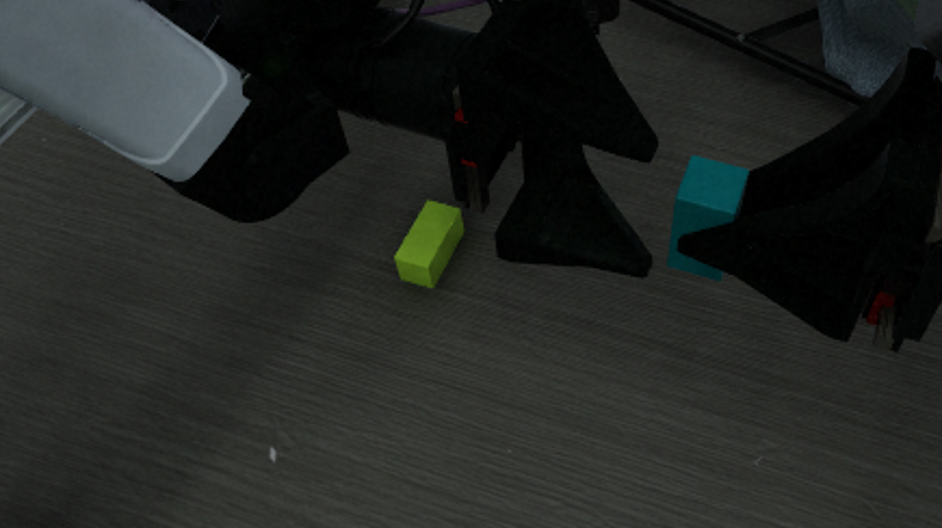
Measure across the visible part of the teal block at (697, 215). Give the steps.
Real size ≈ 2.2 cm
Opposite edges: (673, 209), (724, 222)
Apparent size = √((724 − 673)² + (222 − 209)²) = 53 px
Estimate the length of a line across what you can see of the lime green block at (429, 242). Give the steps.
Real size ≈ 5.7 cm
Opposite edges: (409, 280), (451, 205)
Apparent size = √((451 − 409)² + (280 − 205)²) = 86 px
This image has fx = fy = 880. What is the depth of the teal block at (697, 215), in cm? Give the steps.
Depth = focal length × real size / apparent size = 880 × 2.2 / 53 = 36.5 cm
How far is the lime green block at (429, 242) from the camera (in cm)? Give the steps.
Depth = focal length × real size / apparent size = 880 × 5.7 / 86 = 58.3 cm
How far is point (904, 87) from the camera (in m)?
0.322
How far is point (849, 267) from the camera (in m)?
0.355
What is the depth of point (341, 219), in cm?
61.5
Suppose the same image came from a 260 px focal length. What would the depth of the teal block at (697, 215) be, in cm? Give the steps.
Depth = focal length × real size / apparent size = 260 × 2.2 / 53 = 10.8 cm
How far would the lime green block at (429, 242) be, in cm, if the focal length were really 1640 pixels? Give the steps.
Depth = focal length × real size / apparent size = 1640 × 5.7 / 86 = 108.7 cm
